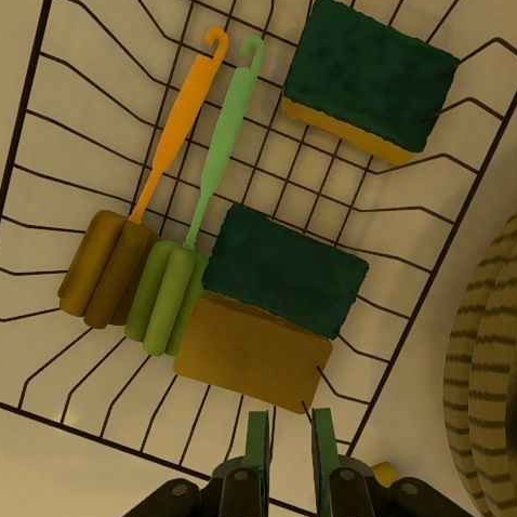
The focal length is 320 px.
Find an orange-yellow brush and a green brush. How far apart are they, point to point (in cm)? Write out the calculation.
Orange-yellow brush: at (121, 243), depth ≈ 22.7 cm
Green brush: at (169, 287), depth ≈ 22.7 cm
Difference across the image ≈ 4.5 cm
Depth difference = 22.7 − 22.7 = 0.0 cm
Total distance = √(difference across the image² + depth difference²) = √(4.5² + 0.0²) = 4.5 cm
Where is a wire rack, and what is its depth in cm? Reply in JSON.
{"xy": [35, 51], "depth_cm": 17.7}
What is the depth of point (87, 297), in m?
0.234
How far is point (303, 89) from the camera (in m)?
0.217
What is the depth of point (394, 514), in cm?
9.7
